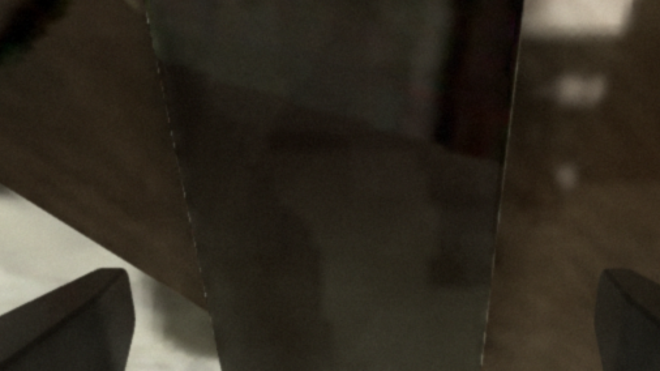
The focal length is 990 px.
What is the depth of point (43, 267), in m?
0.200
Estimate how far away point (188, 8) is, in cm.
10.8
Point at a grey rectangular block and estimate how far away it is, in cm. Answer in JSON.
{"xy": [328, 22], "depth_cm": 10.9}
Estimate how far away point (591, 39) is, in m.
0.132
